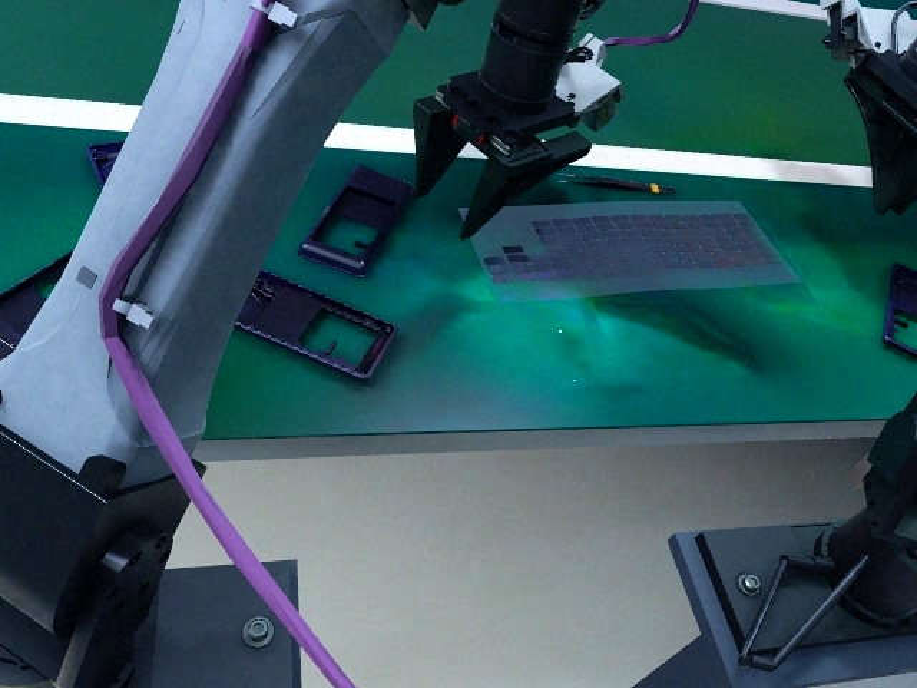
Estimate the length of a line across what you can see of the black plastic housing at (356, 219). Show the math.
True span ≈ 5.4 cm
Endpoints: (329, 204), (386, 237)
Span in the image = sqrt((386 - 329)^2 + (237 - 204)^2) = 66 px
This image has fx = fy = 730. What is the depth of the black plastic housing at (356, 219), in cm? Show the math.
Distance from the camera = focal length * true span / span in the image = 730 * 5.4 / 66 = 59.7 cm
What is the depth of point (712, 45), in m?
0.998
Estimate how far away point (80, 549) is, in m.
0.243
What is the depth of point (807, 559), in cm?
44.8
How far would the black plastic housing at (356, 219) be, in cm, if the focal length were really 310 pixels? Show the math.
Distance from the camera = focal length * true span / span in the image = 310 * 5.4 / 66 = 25.4 cm
